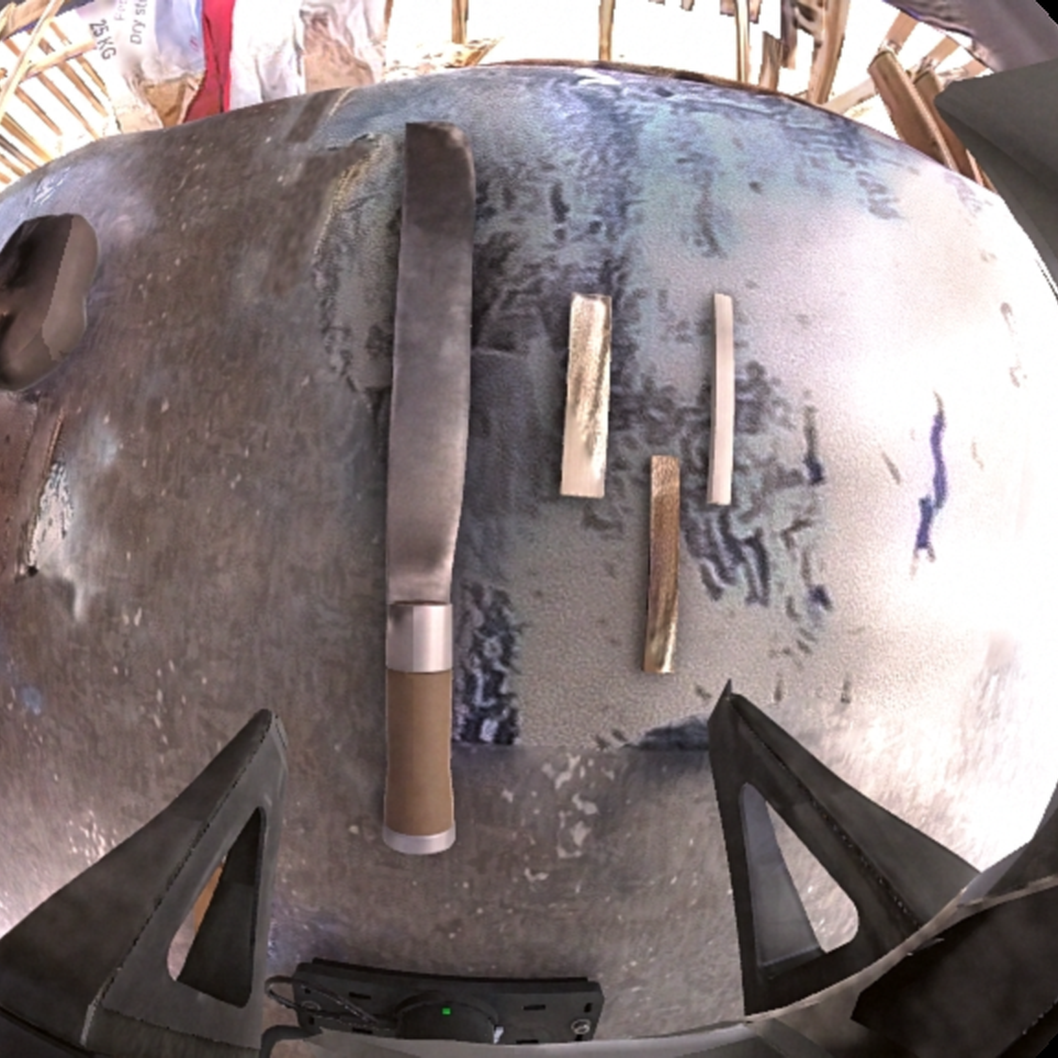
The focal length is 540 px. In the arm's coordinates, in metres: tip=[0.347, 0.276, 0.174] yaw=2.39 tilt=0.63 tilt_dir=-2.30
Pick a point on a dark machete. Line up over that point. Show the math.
Dark machete: pixel (412, 691)
Spot straight below the gripper: (487, 623)
Offset right in the picture ≈ -0.036 m
Offset up in the picture ≈ -0.028 m
Picture right, in the arm's axes = (cos(yaw), sin(yaw)) = (cos(2.39), sin(2.39)) = (-0.731, 0.683)
Picture up, in the arm's axes = (-sin(yaw), cos(yaw)) = (-0.683, -0.731)
Move = offset right × picture right + offset up × picture up = -0.036 × (-0.731, 0.683) + (-0.028) × (-0.683, -0.731) = (0.045, -0.004) m
Goal = tip + move = (0.347, 0.276) + (0.045, -0.004) = (0.392, 0.272) m
Length of the move = √(0.045² + (-0.004)²) = 0.045 m
Already lined up (within 0.02 m)? 0.045 ≥ 0.02, so no
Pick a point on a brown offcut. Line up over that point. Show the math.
Brown offcut: pixel (667, 550)
Spot straight below the gripper: (487, 623)
Offset right in the picture ≈ 0.093 m
Offset up in the picture ≈ 0.036 m
Picture right, in the arm's axes = (cos(yaw), sin(yaw)) = (cos(2.39), sin(2.39)) = (-0.731, 0.683)
Picture up, in the arm's axes = (-sin(yaw), cos(yaw)) = (-0.683, -0.731)
Move = offset right × picture right + offset up × picture up = 0.093 × (-0.731, 0.683) + 0.036 × (-0.683, -0.731) = (-0.093, 0.037) m
Goal = tip + move = (0.347, 0.276) + (-0.093, 0.037) = (0.254, 0.313) m
Length of the move = √((-0.093)² + 0.037²) = 0.100 m
Already lined up (within 0.02 m)? 0.100 ≥ 0.02, so no
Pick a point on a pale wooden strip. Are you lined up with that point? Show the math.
Pale wooden strip: pixel (722, 366)
Spot straight below the gripper: (487, 623)
Offset right in the picture ≈ 0.133 m
Offset up in the picture ≈ 0.139 m
Picture right, in the arm's axes = (cos(yaw), sin(yaw)) = (cos(2.39), sin(2.39)) = (-0.731, 0.683)
Picture up, in the arm's axes = (-sin(yaw), cos(yaw)) = (-0.683, -0.731)
Move = offset right × picture right + offset up × picture up = 0.133 × (-0.731, 0.683) + 0.139 × (-0.683, -0.731) = (-0.192, -0.011) m
Goal = tip + move = (0.347, 0.276) + (-0.192, -0.011) = (0.155, 0.265) m
Length of the move = √((-0.192)² + (-0.011)²) = 0.192 m
Lined up (within 0.02 m)? 0.192 ≥ 0.02, so no
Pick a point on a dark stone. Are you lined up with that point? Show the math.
Dark stone: pixel (48, 265)
Spot straight below the gripper: (487, 623)
Offset right in the picture ≈ -0.279 m
Offset up in the picture ≈ 0.217 m
Picture right, in the arm's axes = (cos(yaw), sin(yaw)) = (cos(2.39), sin(2.39)) = (-0.731, 0.683)
Picture up, in the arm's axes = (-sin(yaw), cos(yaw)) = (-0.683, -0.731)
Move = offset right × picture right + offset up × picture up = -0.279 × (-0.731, 0.683) + 0.217 × (-0.683, -0.731) = (0.056, -0.349) m
Goal = tip + move = (0.347, 0.276) + (0.056, -0.349) = (0.403, -0.073) m
Length of the move = √(0.056² + (-0.349)²) = 0.353 m
Lined up (within 0.02 m)? 0.353 ≥ 0.02, so no
